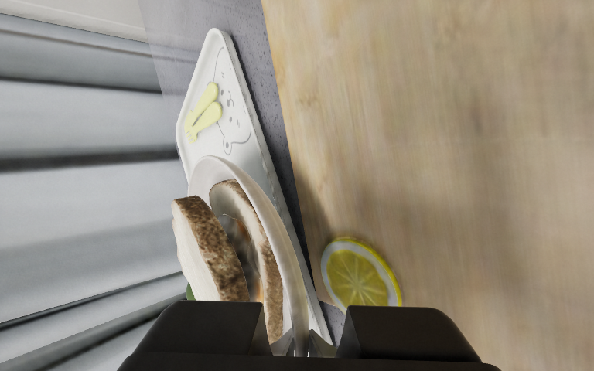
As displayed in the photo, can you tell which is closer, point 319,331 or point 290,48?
point 290,48

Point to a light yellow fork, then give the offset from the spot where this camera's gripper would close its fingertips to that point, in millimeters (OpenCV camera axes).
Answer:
(206,120), offset (-125, -179, 165)

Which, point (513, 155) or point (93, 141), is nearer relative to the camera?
point (513, 155)

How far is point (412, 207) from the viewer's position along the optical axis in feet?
0.37

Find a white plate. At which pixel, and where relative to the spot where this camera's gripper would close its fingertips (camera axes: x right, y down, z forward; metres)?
(222, 167), offset (-0.064, -0.107, 0.049)

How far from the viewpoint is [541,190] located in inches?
3.05

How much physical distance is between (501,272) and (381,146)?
0.07m

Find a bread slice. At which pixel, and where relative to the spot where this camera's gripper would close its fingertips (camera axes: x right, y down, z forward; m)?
(196, 239), offset (-0.065, -0.058, 0.001)

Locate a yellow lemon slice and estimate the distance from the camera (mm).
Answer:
(339,270), 151 mm

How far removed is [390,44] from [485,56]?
1.53 inches

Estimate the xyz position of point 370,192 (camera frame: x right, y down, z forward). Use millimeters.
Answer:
(42, 4, 128)

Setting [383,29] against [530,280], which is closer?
[530,280]

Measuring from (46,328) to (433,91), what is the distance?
22.31 inches

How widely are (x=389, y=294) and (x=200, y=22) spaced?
364 millimetres

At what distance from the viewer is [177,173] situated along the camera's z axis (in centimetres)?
49.1

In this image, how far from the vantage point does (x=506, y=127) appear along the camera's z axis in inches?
3.20

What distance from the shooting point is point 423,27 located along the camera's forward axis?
9.5 cm

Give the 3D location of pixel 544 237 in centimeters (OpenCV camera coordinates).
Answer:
(8.7, 1.8, 7.9)

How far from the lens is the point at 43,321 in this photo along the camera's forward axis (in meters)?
0.35

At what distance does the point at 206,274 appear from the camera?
0.468 ft

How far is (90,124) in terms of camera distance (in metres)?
0.44
